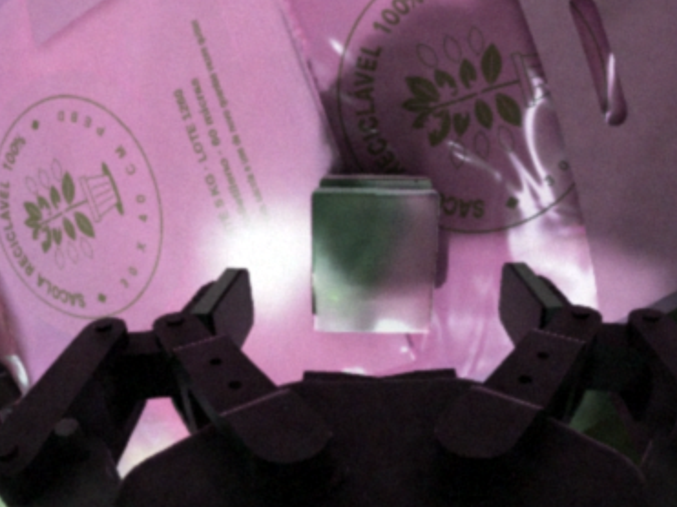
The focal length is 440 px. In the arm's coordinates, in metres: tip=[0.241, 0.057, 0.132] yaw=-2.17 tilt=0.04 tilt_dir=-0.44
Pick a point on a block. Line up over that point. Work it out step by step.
Block: pixel (374, 236)
Going straight down, the gripper lands at: (375, 242)
Gap right in the image ≈ -0.001 m
Gap up in the image ≈ 0.003 m
Image right, in the arm's axes = (cos(yaw), sin(yaw)) = (cos(-2.17), sin(-2.17)) = (-0.564, -0.826)
Image up, in the arm's axes = (-sin(yaw), cos(yaw)) = (0.826, -0.564)
Move = gap right × image right + gap up × image up = -0.001 × (-0.564, -0.826) + 0.003 × (0.826, -0.564) = (0.003, -0.001) m
Goal = tip + move = (0.241, 0.057) + (0.003, -0.001) = (0.244, 0.056) m
Distance to move = √(0.003² + (-0.001)²) = 0.003 m
Lined up to begin with (within 0.02 m)? 0.003 < 0.02, so yes
